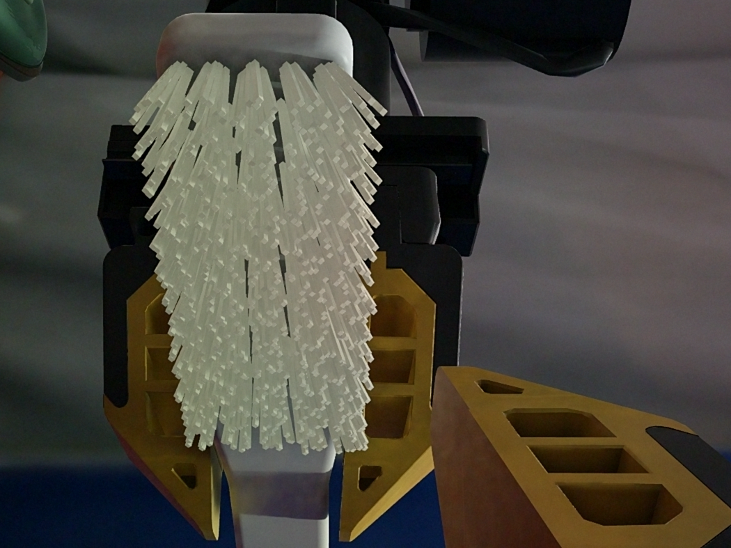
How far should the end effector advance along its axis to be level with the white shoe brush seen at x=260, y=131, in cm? 1.7 cm
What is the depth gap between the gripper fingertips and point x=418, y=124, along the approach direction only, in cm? 11.8 cm
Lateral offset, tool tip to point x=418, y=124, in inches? 1.8 in to the right
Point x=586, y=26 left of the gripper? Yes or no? no
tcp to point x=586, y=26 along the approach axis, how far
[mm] 177 mm
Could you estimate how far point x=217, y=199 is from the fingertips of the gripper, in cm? 3.2 cm
